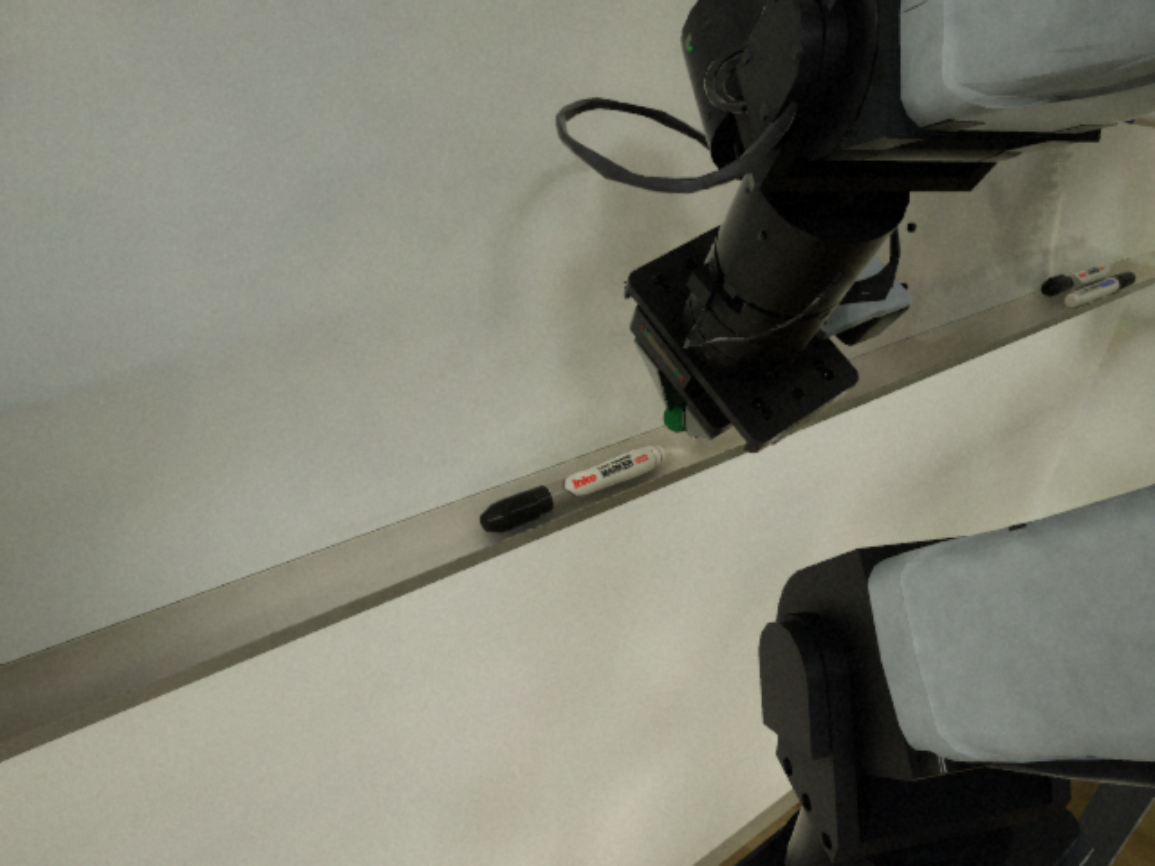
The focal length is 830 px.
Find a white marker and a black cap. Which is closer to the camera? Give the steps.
White marker: pixel (639, 457), depth: about 53.9 cm
Black cap: pixel (515, 511), depth: about 48.2 cm
Compare the depths: 48.2 < 53.9
Answer: black cap
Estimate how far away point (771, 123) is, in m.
0.241
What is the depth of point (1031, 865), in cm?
32.1
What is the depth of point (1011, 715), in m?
0.190
